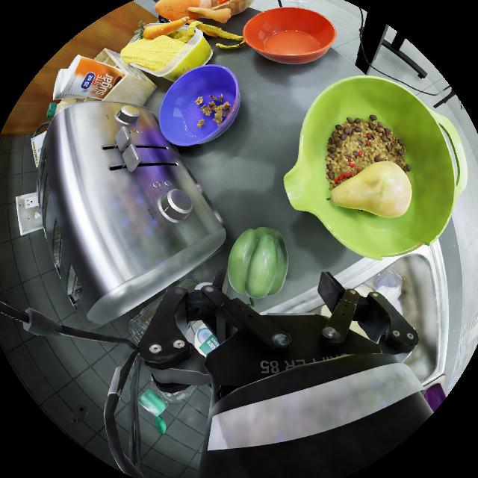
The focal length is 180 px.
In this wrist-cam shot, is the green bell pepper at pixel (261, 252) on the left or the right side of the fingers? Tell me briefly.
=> Left, no doubt.
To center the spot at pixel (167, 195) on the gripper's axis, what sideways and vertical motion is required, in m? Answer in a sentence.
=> Shift 0.106 meters left and 0.075 meters up.
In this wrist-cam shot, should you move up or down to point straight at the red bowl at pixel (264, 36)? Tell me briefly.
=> Up, in the image.
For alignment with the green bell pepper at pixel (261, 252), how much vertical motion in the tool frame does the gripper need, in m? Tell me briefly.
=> 0.011 meters up.
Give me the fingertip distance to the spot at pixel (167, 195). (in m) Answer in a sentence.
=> I estimate 0.131 meters.
